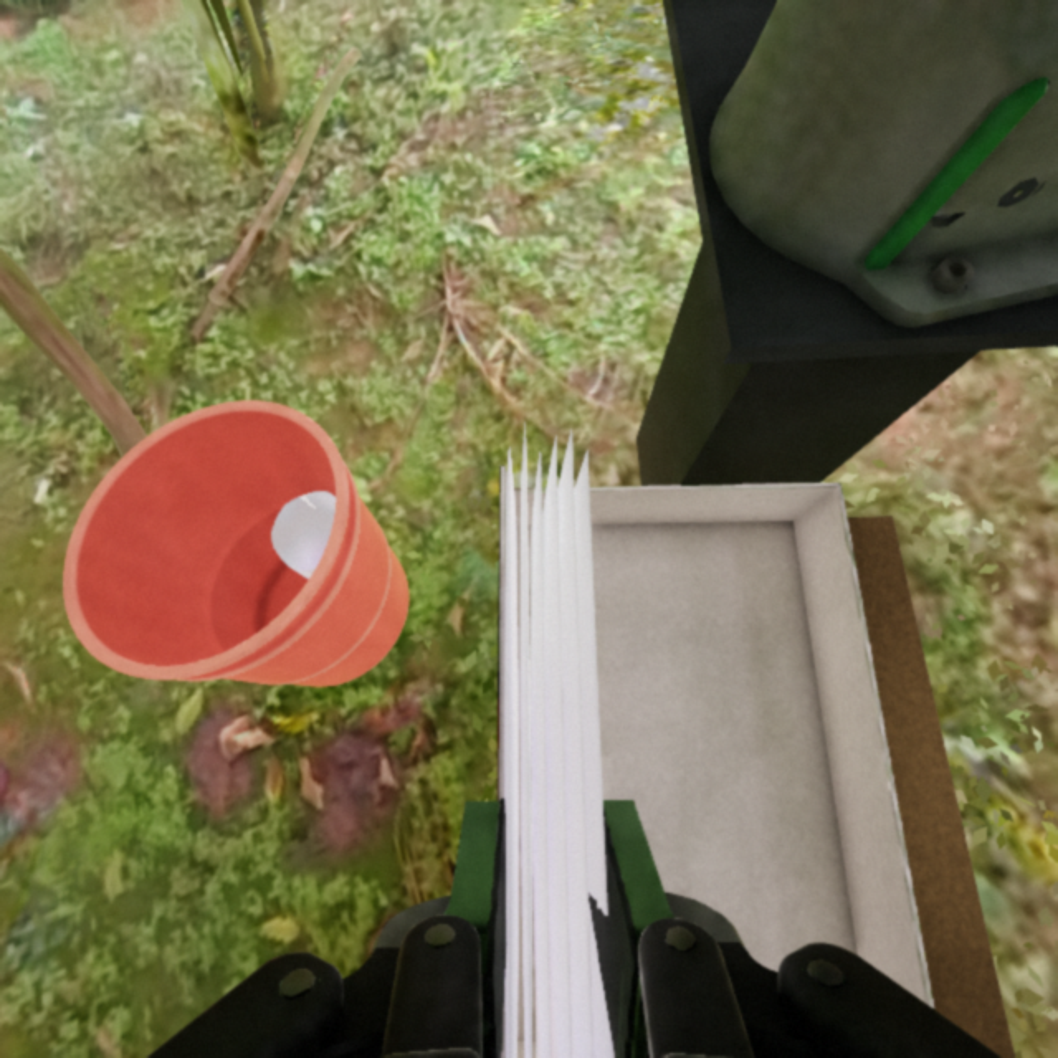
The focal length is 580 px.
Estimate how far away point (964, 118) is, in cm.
18.6
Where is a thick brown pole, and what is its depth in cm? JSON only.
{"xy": [53, 331], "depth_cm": 66.8}
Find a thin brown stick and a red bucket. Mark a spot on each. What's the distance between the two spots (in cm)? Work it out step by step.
Thin brown stick: at (309, 131), depth ≈ 111.9 cm
Red bucket: at (194, 481), depth ≈ 64.7 cm
Offset across the image ≈ 71.2 cm
Depth offset = 111.9 − 64.7 = 47.2 cm
Straight-line distance = √(offset across the image² + depth offset²) = √(71.2² + 47.2²) = 85.4 cm
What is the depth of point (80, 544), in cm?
55.6
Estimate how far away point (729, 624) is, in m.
0.334
